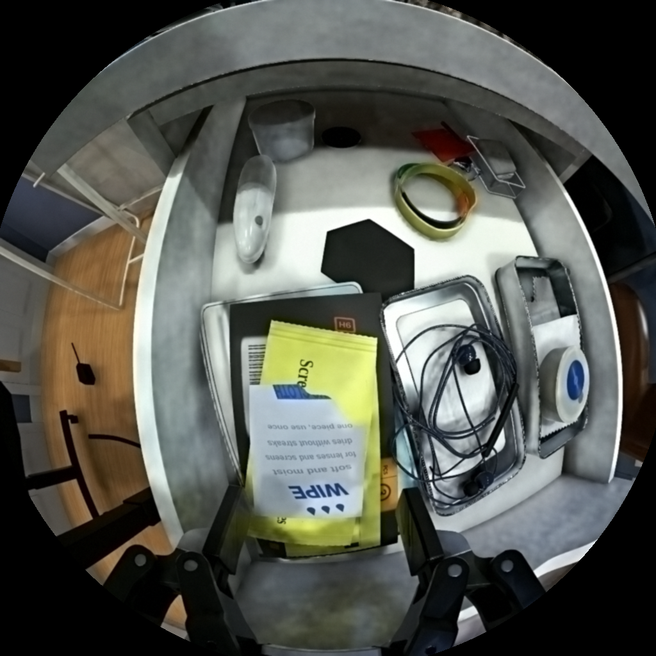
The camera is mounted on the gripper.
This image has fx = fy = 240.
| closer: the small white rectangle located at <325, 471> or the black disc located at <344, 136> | the small white rectangle |
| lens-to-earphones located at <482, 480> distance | 4.3 inches |
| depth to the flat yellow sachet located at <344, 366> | 4.7 inches |
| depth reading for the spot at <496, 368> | 5.3 inches |
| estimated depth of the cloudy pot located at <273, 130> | 5.2 inches |
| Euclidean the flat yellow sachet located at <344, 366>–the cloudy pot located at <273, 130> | 7.1 inches |
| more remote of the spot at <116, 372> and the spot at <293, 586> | the spot at <116, 372> |
